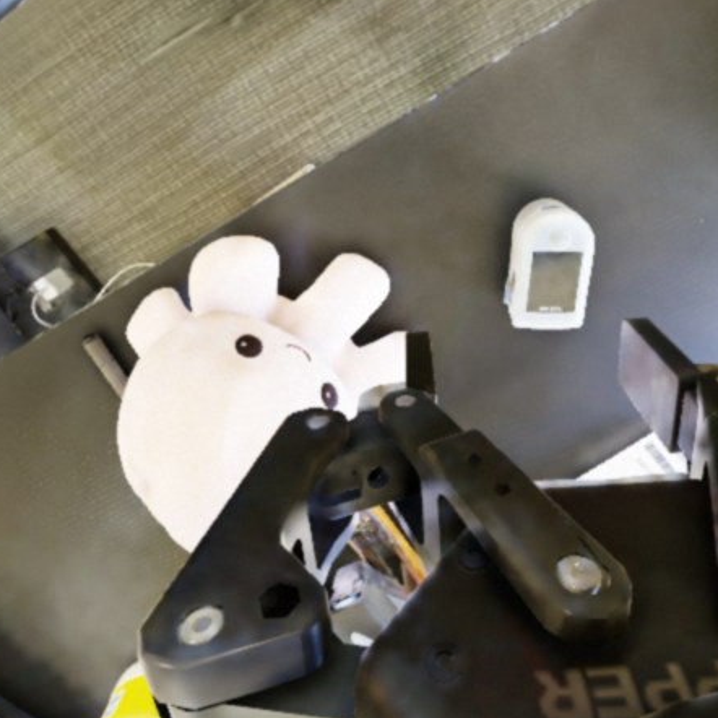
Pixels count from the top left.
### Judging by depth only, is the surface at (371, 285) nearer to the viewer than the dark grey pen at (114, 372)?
Yes

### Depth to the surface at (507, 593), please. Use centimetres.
Approx. 7.9cm

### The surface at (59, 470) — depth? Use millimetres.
Approx. 395mm

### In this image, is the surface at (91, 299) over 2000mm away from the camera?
No

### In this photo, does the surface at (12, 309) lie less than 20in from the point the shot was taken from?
No

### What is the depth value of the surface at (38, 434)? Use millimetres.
Approx. 381mm

